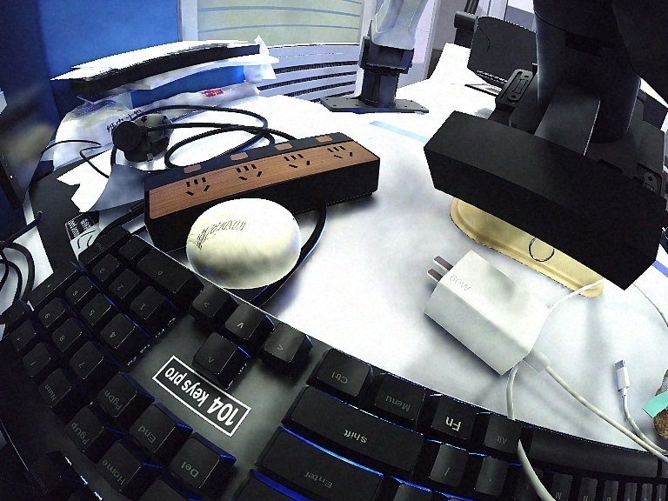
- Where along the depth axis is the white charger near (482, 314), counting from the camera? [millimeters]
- about 144 mm
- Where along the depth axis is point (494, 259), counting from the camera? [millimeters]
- about 224 mm
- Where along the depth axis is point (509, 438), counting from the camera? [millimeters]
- about 88 mm
